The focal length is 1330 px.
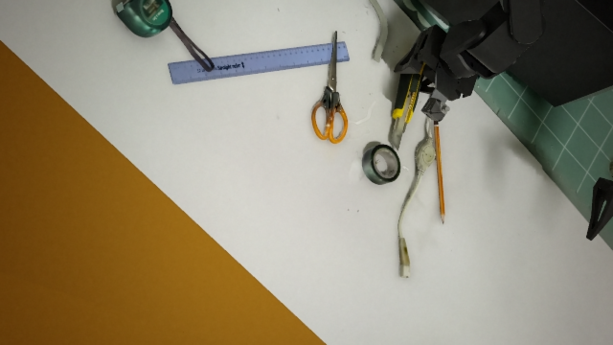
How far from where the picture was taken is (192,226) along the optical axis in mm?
838

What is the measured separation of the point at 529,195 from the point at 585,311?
210 mm

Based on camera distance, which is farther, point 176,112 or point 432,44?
point 432,44

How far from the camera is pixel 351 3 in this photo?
1993 millimetres

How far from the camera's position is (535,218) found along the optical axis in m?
2.116

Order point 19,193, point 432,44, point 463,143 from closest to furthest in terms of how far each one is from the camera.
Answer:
1. point 19,193
2. point 432,44
3. point 463,143

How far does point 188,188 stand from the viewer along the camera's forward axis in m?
1.742

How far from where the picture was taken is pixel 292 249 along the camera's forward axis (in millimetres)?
1818

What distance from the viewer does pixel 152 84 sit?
1.749 m

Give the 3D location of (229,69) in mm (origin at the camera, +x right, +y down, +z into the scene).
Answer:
(-106, -142, 1826)

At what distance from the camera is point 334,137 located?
191.0cm

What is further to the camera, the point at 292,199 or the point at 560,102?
the point at 560,102

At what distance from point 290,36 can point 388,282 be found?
380 mm

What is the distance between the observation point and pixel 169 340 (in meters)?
0.808

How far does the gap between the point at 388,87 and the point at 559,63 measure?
283mm

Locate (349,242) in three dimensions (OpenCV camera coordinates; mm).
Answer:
(60, 100, 1879)

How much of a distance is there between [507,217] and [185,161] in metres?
0.583
